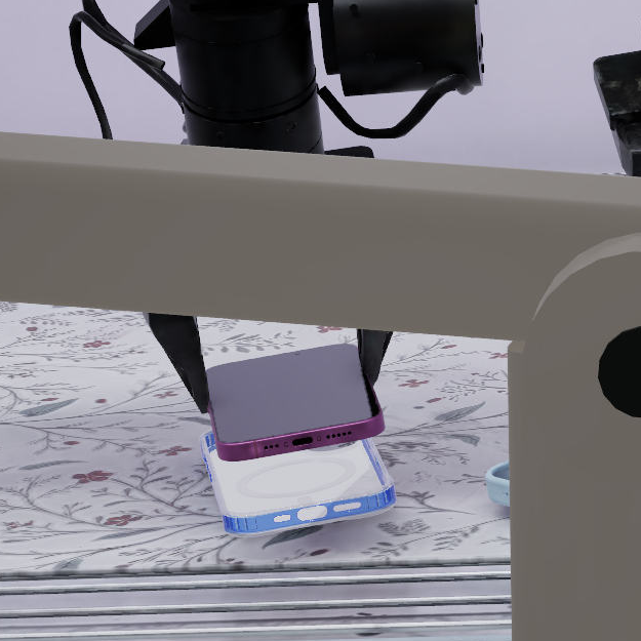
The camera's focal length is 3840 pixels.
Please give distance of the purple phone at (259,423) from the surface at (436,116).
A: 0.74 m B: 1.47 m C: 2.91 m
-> A: 0.74 m
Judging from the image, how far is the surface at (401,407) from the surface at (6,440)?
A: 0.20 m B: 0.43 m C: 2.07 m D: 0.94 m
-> A: 0.20 m
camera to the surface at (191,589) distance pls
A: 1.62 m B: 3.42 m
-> A: 1.62 m
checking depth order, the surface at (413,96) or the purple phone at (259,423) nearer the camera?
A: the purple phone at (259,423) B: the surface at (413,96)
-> A: the purple phone at (259,423)
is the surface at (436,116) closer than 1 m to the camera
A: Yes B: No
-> B: No
